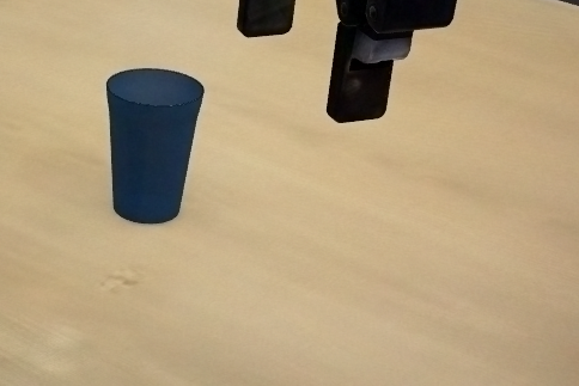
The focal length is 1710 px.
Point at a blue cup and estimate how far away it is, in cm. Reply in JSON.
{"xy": [147, 170], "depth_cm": 146.9}
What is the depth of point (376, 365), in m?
1.302
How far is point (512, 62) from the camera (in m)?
1.934
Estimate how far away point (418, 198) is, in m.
1.581
